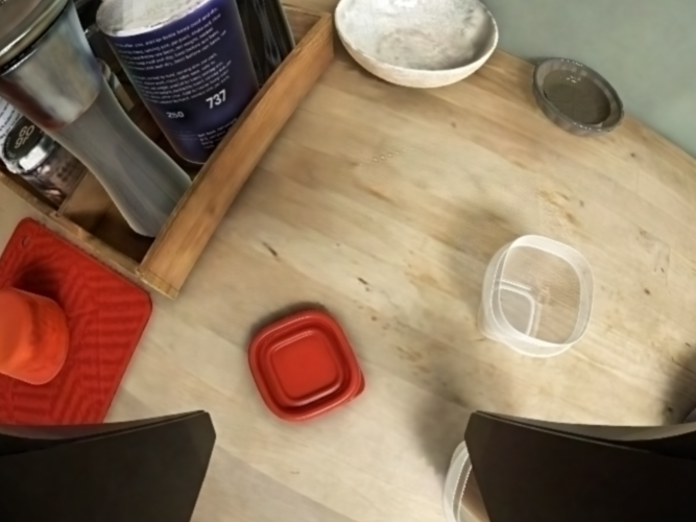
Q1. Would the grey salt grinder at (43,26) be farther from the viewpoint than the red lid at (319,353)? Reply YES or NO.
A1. NO

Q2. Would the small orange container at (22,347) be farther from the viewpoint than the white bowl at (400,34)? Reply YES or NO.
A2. NO

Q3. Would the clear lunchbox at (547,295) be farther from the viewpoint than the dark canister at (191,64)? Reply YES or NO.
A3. YES

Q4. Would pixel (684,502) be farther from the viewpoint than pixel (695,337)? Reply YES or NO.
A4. NO

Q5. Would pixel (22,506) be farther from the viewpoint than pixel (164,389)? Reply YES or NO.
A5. NO

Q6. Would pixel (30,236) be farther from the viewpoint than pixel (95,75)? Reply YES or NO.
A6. YES

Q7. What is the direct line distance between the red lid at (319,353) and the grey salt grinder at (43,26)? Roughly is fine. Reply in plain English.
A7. Roughly 24cm in a straight line.

